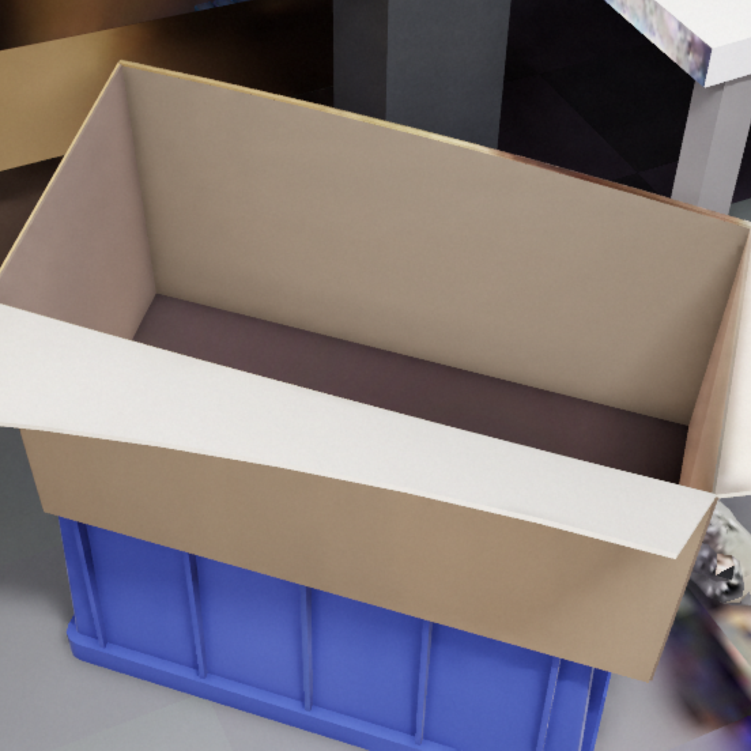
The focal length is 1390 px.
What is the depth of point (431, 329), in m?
1.439
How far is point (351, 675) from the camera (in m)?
1.402
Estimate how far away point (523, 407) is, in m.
1.419
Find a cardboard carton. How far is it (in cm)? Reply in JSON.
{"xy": [256, 272], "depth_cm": 148.3}
